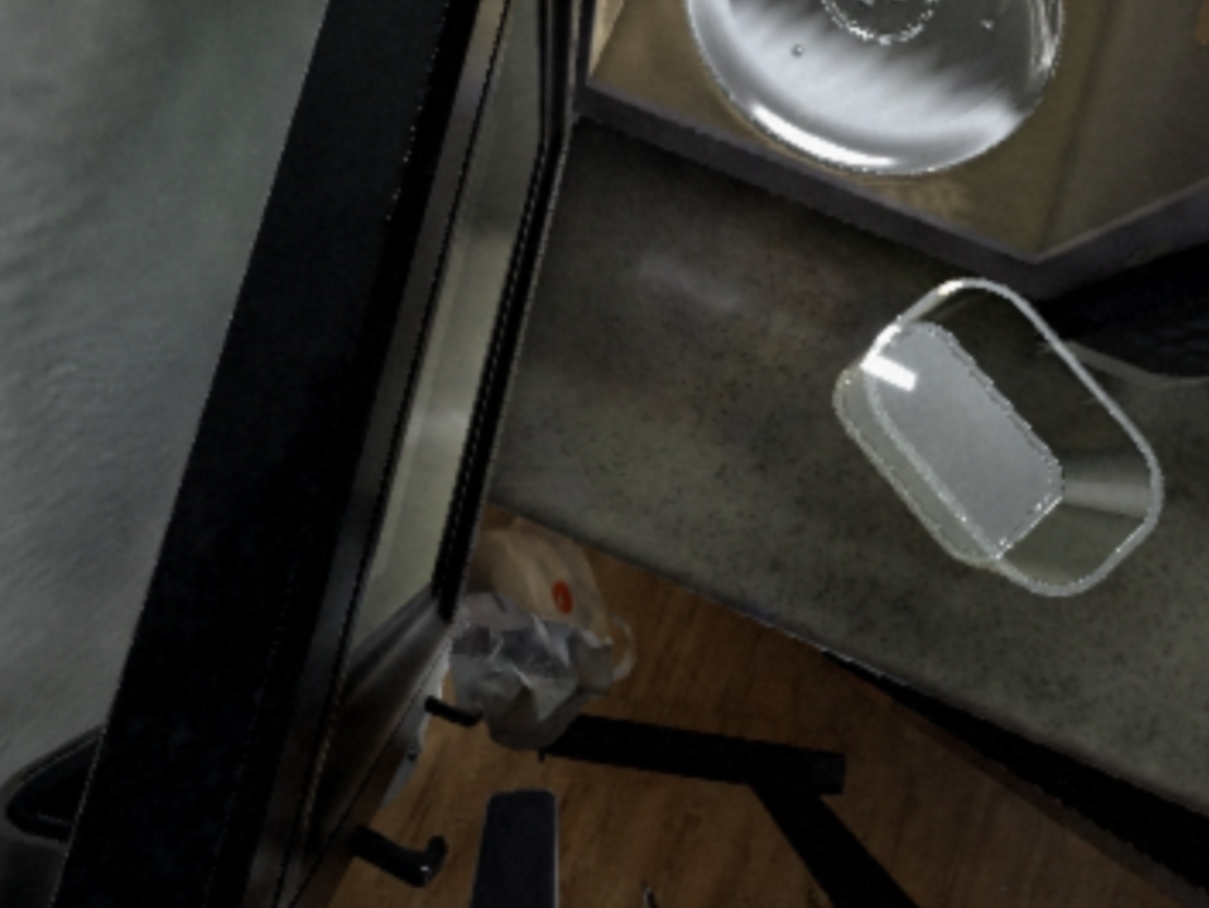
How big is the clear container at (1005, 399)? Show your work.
Real size: about 20.1 cm
Edges: (894, 319), (1112, 571)
Apparent size = sqrt((1112 - 894)^2 + (571 - 319)^2) = 333 px
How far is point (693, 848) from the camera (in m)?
1.157
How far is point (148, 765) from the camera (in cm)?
8.9
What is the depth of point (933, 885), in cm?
117.1
